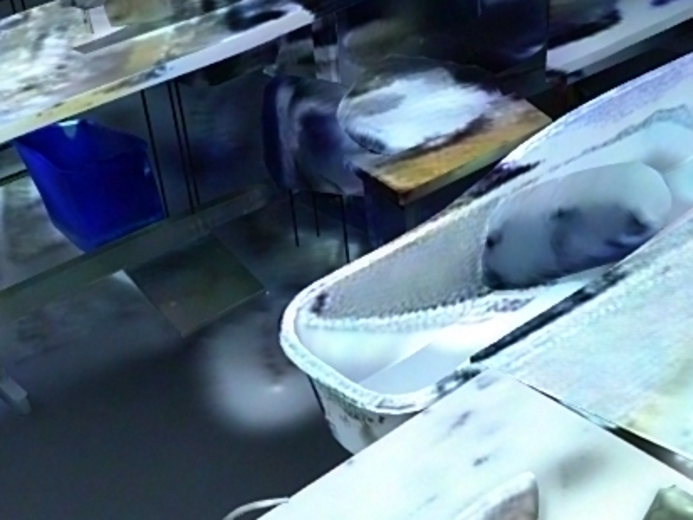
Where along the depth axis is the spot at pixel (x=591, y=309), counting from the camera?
About 128 cm
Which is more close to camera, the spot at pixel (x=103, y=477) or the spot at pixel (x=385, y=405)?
The spot at pixel (x=385, y=405)
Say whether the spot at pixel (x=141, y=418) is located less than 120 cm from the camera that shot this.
No
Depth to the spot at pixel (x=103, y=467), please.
About 223 cm
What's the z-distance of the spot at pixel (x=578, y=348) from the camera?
About 122 cm
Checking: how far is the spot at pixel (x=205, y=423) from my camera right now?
About 233 cm
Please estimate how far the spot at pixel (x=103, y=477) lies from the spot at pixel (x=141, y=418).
About 19 cm
